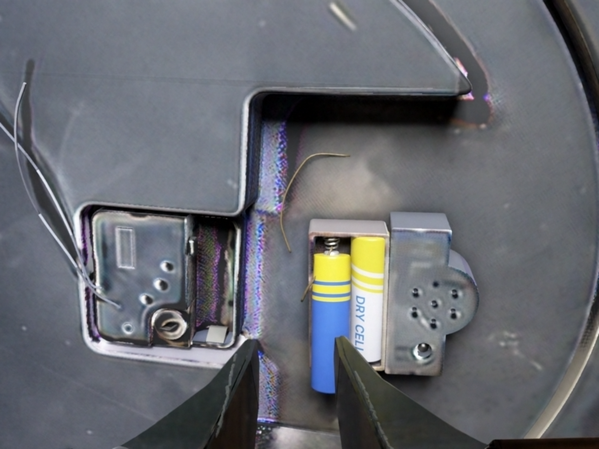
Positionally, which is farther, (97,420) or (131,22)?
(97,420)

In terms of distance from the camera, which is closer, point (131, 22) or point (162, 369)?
point (131, 22)

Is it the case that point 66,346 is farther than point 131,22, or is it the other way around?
point 66,346

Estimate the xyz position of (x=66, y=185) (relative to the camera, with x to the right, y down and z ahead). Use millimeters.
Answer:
(-80, -13, 183)

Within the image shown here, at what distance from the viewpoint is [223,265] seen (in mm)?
206

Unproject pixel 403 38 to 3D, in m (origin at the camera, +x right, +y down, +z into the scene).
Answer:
(0.031, -0.055, 0.156)

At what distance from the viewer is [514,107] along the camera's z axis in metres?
0.18

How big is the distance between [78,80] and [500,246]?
0.514ft

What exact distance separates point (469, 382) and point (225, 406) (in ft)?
0.47

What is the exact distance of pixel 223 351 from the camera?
0.681 ft

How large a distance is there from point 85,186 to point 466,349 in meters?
0.15

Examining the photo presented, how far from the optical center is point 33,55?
6.69 inches

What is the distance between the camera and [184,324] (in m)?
0.20

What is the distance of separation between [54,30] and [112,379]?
128mm

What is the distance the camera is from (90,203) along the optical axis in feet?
0.60

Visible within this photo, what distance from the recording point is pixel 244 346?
13.8cm

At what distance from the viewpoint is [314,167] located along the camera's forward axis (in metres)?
0.19
